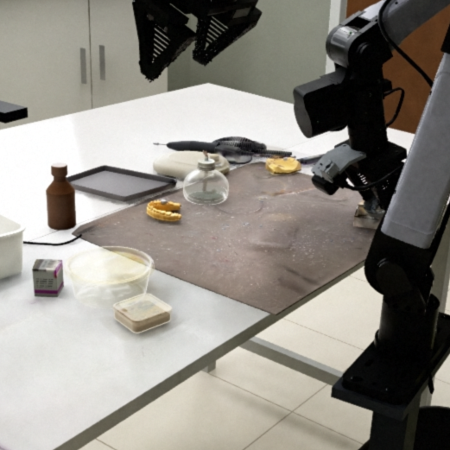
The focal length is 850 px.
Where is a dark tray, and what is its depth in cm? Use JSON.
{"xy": [140, 185], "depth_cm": 139.9}
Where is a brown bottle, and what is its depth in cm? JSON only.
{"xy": [65, 203], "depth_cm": 120.3}
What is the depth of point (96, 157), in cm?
151.9
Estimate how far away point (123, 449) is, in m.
1.99
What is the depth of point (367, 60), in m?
1.16
